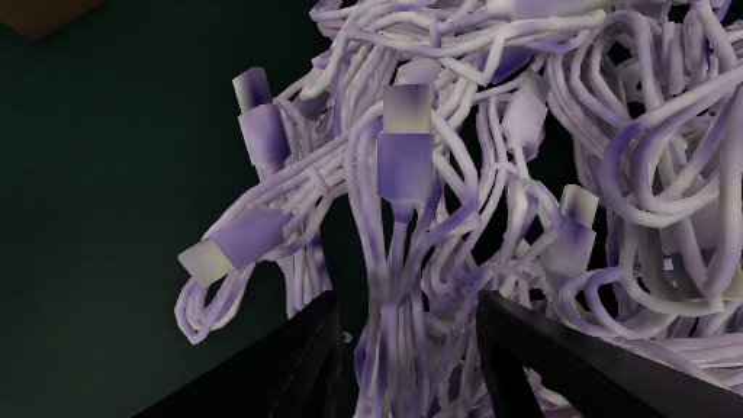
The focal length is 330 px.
For a straight-on approach to the point at (x=225, y=174), shift the end effector 70mm left and 23mm up.
With respect to the gripper tips, the lateral displacement of the point at (x=166, y=28) is 100mm left.
Depth-wise, along the approach, the point at (x=166, y=28) lies in front of the fingers by 88mm.
The approach depth from the fingertips to the point at (x=431, y=298) is about 21mm.
The left-right offset of the point at (x=431, y=298) with respect to the end effector is 11mm right.
Along the tool axis, the point at (x=225, y=174) sits beyond the tool tip by 57mm.
